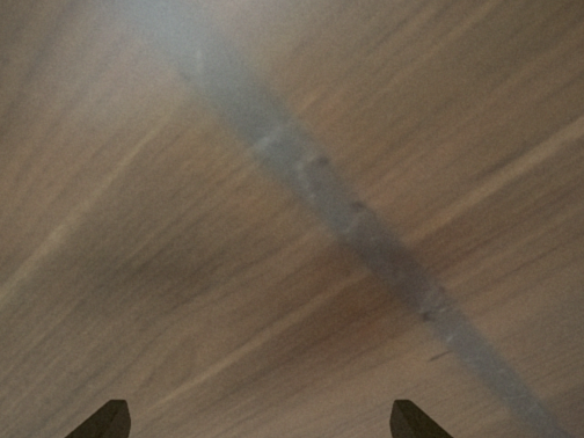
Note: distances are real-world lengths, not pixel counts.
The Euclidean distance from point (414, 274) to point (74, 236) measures 6 inches.
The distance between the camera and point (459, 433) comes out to 11 inches.
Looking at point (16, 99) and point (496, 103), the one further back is point (496, 103).
